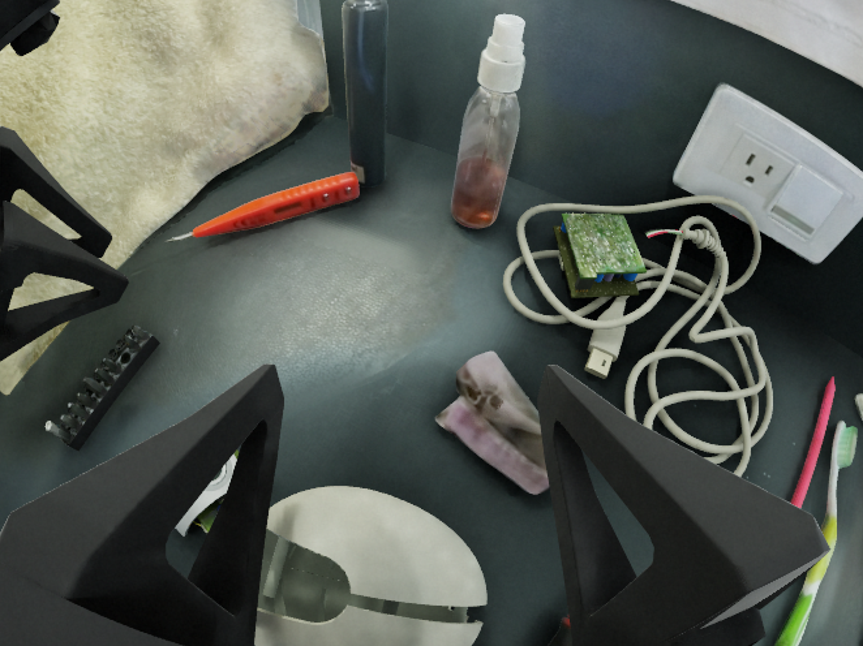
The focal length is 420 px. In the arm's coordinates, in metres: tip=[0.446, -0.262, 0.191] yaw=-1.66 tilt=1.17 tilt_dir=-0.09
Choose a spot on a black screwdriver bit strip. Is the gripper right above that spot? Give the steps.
Black screwdriver bit strip: pixel (95, 393)
Where the gripper would land: (413, 460)
Gap right in the image ≈ -0.178 m
Gap up in the image ≈ 0.016 m
Image right, in the arm's axes = (cos(yaw), sin(yaw)) = (cos(-1.66), sin(-1.66)) = (-0.089, -0.996)
Image up, in the arm's axes = (-sin(yaw), cos(yaw)) = (0.996, -0.089)
Move = gap right × image right + gap up × image up = -0.178 × (-0.089, -0.996) + 0.016 × (0.996, -0.089) = (0.032, 0.176) m
Target = tip + move = (0.446, -0.262) + (0.032, 0.176) = (0.478, -0.086) m
Length of the move = √(0.032² + 0.176²) = 0.179 m
Lined up (within 0.02 m)? 0.179 ≥ 0.02, so no
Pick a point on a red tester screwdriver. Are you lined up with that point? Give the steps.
Red tester screwdriver: pixel (335, 188)
Where the gripper would land: (413, 460)
Gap right in the image ≈ -0.052 m
Gap up in the image ≈ 0.165 m
Image right, in the arm's axes = (cos(yaw), sin(yaw)) = (cos(-1.66), sin(-1.66)) = (-0.089, -0.996)
Image up, in the arm's axes = (-sin(yaw), cos(yaw)) = (0.996, -0.089)
Move = gap right × image right + gap up × image up = -0.052 × (-0.089, -0.996) + 0.165 × (0.996, -0.089) = (0.169, 0.037) m
Target = tip + move = (0.446, -0.262) + (0.169, 0.037) = (0.615, -0.225) m
Length of the move = √(0.169² + 0.037²) = 0.173 m
Lined up (within 0.02 m)? 0.173 ≥ 0.02, so no
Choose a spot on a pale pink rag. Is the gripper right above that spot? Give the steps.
Pale pink rag: pixel (512, 422)
Where the gripper would land: (413, 460)
Gap right in the image ≈ 0.045 m
Gap up in the image ≈ 0.014 m
Image right, in the arm's axes = (cos(yaw), sin(yaw)) = (cos(-1.66), sin(-1.66)) = (-0.089, -0.996)
Image up, in the arm's axes = (-sin(yaw), cos(yaw)) = (0.996, -0.089)
Move = gap right × image right + gap up × image up = 0.045 × (-0.089, -0.996) + 0.014 × (0.996, -0.089) = (0.010, -0.046) m
Target = tip + move = (0.446, -0.262) + (0.010, -0.046) = (0.456, -0.308) m
Length of the move = √(0.010² + (-0.046)²) = 0.047 m
Lined up (within 0.02 m)? 0.047 ≥ 0.02, so no
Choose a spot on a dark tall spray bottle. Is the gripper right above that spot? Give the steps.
Dark tall spray bottle: pixel (360, 82)
Where the gripper would land: (413, 460)
Gap right in the image ≈ -0.031 m
Gap up in the image ≈ 0.182 m
Image right, in the arm's axes = (cos(yaw), sin(yaw)) = (cos(-1.66), sin(-1.66)) = (-0.089, -0.996)
Image up, in the arm's axes = (-sin(yaw), cos(yaw)) = (0.996, -0.089)
Move = gap right × image right + gap up × image up = -0.031 × (-0.089, -0.996) + 0.182 × (0.996, -0.089) = (0.184, 0.015) m
Target = tip + move = (0.446, -0.262) + (0.184, 0.015) = (0.630, -0.247) m
Length of the move = √(0.184² + 0.015²) = 0.185 m
Lined up (within 0.02 m)? 0.185 ≥ 0.02, so no
